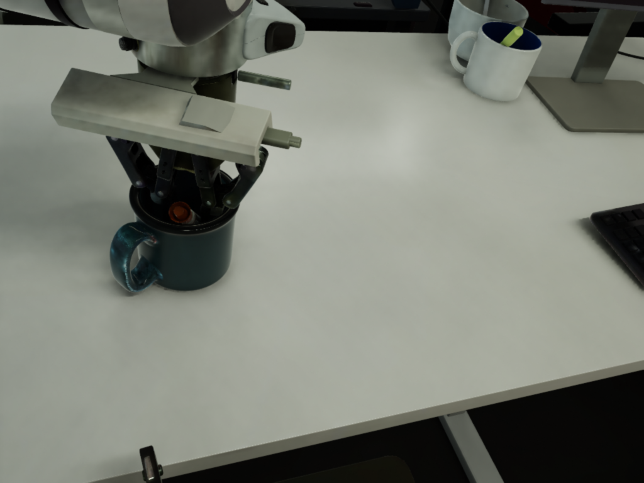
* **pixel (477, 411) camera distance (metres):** 1.524
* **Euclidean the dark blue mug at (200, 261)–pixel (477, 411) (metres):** 1.183
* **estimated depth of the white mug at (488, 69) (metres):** 0.951
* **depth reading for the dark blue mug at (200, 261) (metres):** 0.555
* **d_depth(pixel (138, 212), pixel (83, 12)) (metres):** 0.229
